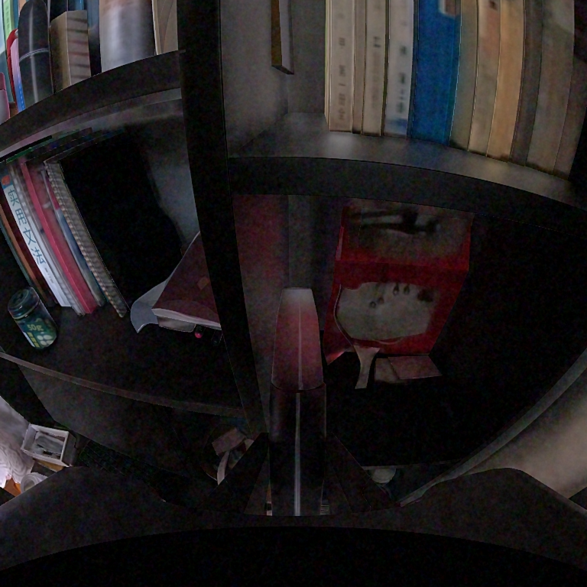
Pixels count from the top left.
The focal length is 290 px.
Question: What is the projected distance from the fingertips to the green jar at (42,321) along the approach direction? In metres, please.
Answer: 0.130 m

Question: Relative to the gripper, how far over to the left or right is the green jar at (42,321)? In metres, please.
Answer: left 0.284 m

